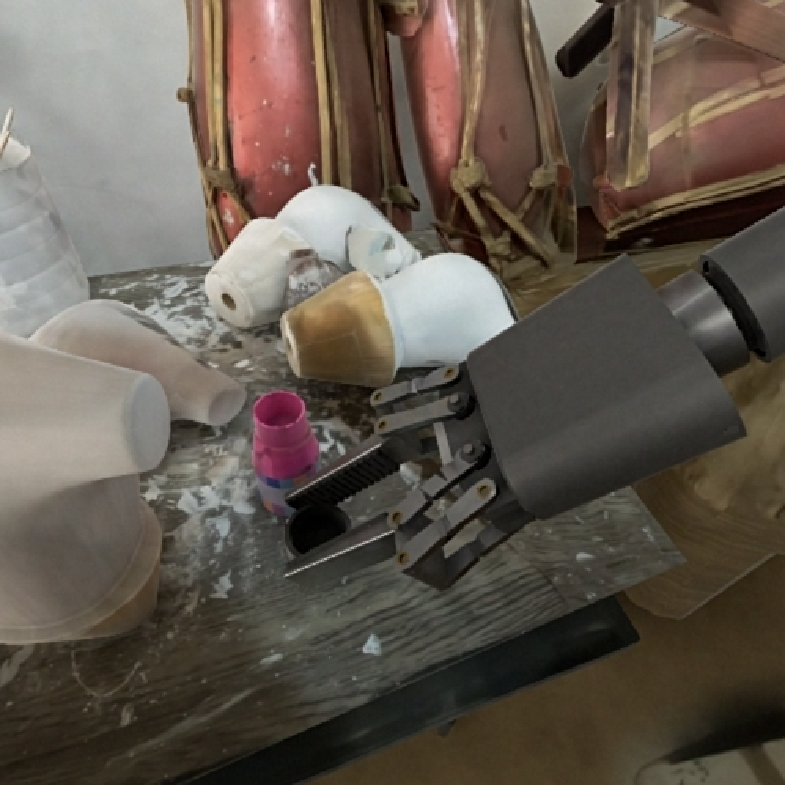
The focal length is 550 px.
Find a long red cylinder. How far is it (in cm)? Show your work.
Pixel: (468, 46)
Endpoints: (408, 106), (548, 74)
Span in the image = sqrt((548 - 408)^2 + (106 - 74)^2) = 144 px
True span ≈ 16.7 cm
Distance from the camera = focal length * true span / span in the image = 550 * 16.7 / 144 = 63.8 cm
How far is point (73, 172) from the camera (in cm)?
70.8
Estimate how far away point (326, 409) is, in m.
0.41
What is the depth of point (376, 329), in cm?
36.6
